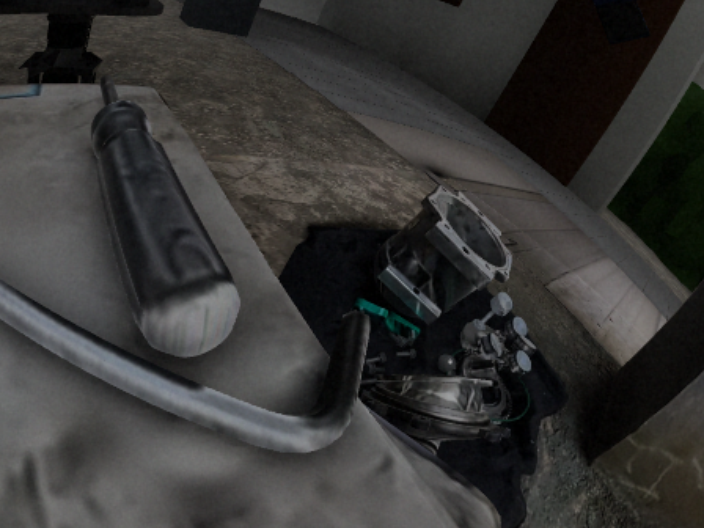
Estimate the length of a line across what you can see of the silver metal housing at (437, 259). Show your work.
True span ≈ 12.3 cm
Endpoints: (404, 226), (469, 292)
Apparent span = √((469 − 404)² + (292 − 226)²) = 93 px
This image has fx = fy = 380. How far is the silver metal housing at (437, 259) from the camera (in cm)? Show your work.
Distance from the camera = focal length × true span ÷ apparent span = 380 × 12.3 ÷ 93 = 50.3 cm
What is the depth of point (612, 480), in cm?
43.5
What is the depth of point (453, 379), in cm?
29.7
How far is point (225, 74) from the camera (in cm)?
104.9
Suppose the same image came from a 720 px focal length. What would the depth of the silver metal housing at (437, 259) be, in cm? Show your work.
Distance from the camera = focal length × true span ÷ apparent span = 720 × 12.3 ÷ 93 = 95.2 cm
